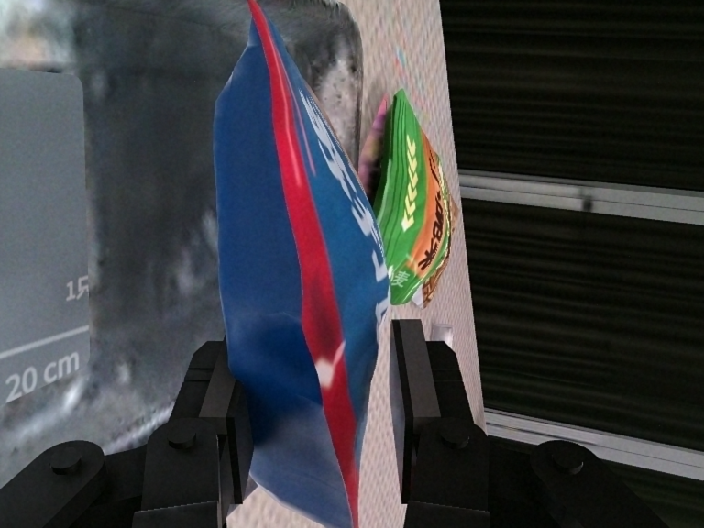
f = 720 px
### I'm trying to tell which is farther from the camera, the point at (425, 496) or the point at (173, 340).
the point at (173, 340)

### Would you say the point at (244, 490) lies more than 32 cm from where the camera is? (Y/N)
N

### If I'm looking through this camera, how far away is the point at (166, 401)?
23.5 cm

